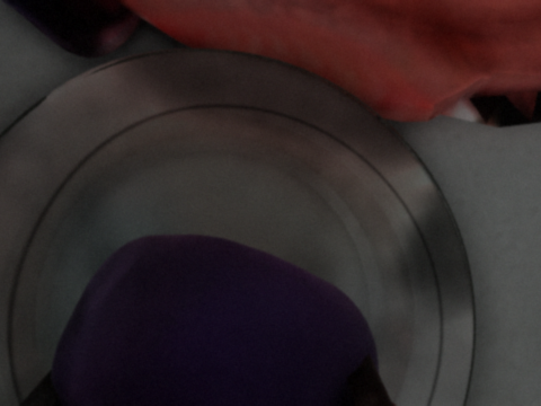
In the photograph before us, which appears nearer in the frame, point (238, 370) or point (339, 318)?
point (238, 370)

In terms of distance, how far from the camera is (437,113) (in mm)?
228

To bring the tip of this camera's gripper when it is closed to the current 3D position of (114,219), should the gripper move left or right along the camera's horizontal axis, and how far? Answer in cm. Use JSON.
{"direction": "left", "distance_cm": 3.5}

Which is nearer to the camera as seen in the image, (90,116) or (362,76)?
(90,116)

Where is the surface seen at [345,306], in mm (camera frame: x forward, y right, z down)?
(137, 16, 22)

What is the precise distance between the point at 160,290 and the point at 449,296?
0.114m

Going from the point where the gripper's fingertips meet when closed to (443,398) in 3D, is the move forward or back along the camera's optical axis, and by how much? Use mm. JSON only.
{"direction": "forward", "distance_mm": 43}

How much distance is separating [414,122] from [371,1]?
4.6 cm

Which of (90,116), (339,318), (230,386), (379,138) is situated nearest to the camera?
(230,386)

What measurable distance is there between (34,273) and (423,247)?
4.66 inches

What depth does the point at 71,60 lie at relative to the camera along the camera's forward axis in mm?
198

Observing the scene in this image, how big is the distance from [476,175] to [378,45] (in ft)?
0.200

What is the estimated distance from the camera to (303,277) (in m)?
0.130

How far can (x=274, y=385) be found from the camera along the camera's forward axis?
110 mm

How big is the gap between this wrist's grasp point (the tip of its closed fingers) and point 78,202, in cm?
7.2

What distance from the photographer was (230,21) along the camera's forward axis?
19.8cm

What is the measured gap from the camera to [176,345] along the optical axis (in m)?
0.109

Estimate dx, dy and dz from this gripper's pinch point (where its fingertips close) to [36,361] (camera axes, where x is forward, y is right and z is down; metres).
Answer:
(0.024, -0.052, 0.002)

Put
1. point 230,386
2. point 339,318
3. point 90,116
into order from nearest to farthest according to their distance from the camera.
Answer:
point 230,386 < point 339,318 < point 90,116

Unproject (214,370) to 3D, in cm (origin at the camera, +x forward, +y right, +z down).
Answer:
(10.7, -1.0, 2.9)

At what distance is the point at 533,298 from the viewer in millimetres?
226

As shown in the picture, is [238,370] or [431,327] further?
[431,327]

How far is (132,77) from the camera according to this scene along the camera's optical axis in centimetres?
18.6

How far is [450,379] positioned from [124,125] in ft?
0.410

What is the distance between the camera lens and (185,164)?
0.199 metres

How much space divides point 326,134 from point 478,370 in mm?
96

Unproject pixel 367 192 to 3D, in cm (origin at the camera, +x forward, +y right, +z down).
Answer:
(20.4, 3.2, -0.3)
